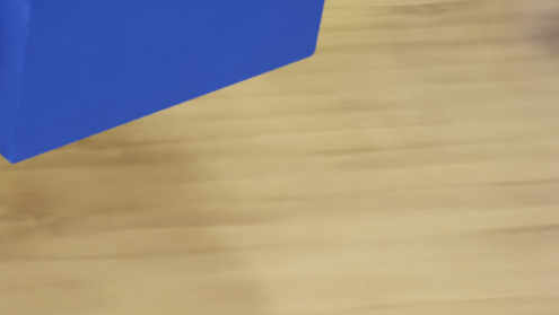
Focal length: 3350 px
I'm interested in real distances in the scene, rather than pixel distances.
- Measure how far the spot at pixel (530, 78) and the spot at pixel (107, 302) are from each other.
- 12.0 cm
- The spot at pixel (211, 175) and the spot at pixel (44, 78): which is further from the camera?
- the spot at pixel (211, 175)
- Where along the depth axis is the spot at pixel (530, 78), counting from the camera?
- 63.9 cm
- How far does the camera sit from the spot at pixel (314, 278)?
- 56.6 cm
